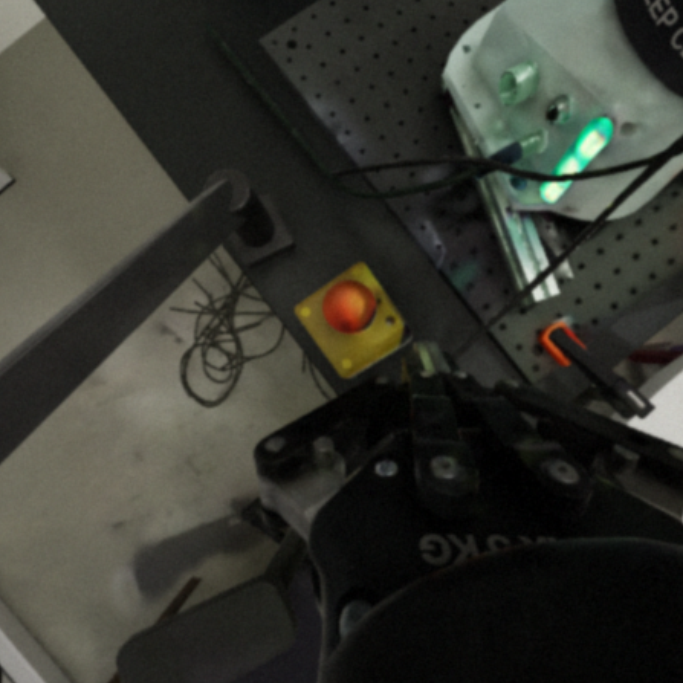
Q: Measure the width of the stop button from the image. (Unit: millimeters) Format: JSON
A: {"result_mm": 72}
